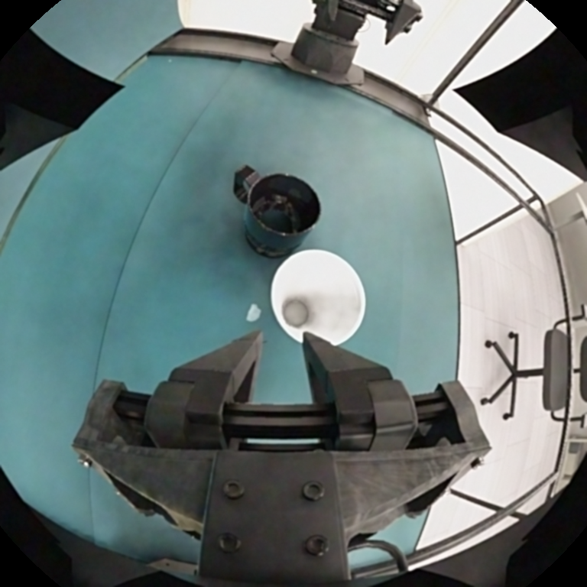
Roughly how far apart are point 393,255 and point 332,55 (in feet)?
1.322

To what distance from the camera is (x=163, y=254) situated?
25.9 cm

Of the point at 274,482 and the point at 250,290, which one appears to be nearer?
the point at 274,482

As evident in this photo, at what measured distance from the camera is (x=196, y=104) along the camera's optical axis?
1.072ft

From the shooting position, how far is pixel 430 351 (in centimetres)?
31.7

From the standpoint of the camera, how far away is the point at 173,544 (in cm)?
17.2

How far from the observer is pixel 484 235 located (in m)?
1.265

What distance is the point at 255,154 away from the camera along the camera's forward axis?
32.4 cm

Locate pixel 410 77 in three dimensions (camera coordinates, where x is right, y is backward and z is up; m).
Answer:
(0.391, -0.588, 0.724)

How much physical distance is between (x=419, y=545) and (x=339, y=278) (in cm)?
179.7

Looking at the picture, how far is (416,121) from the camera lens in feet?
1.481

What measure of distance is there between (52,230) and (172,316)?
0.217 meters

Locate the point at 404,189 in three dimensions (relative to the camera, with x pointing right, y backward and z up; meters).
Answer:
(0.188, -0.385, 0.175)

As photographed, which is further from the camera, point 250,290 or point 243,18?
point 243,18

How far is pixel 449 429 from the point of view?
0.252 feet

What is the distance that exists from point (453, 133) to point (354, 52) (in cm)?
66.8

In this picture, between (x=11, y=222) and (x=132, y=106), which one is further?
(x=132, y=106)
